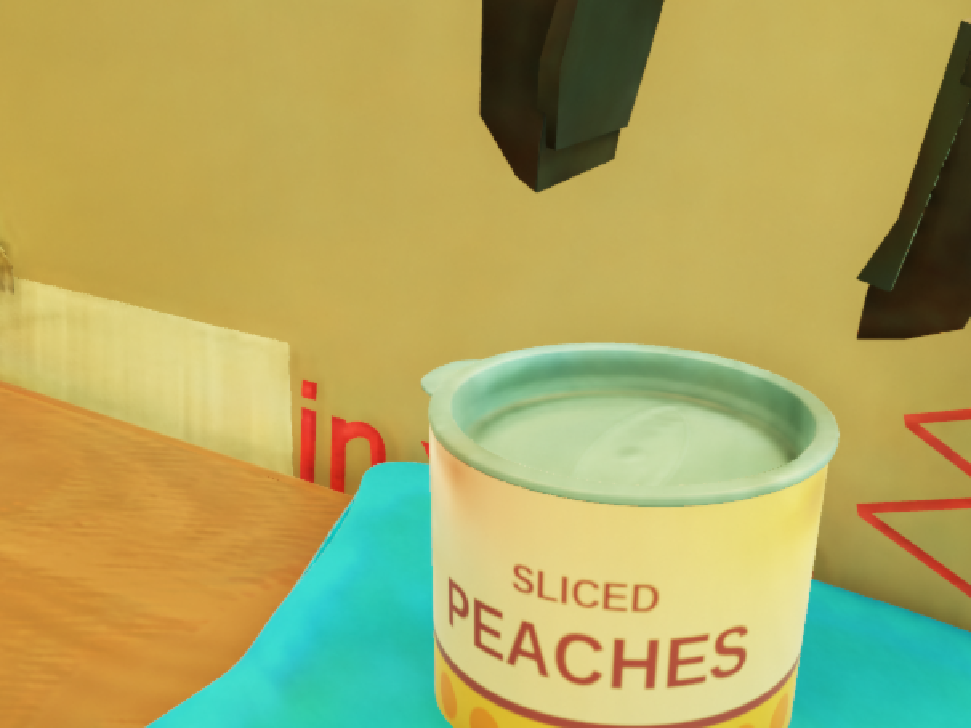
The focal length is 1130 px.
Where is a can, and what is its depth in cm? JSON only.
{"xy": [672, 616], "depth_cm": 15.6}
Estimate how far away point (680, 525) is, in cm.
15.1
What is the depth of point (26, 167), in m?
0.342
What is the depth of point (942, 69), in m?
0.209
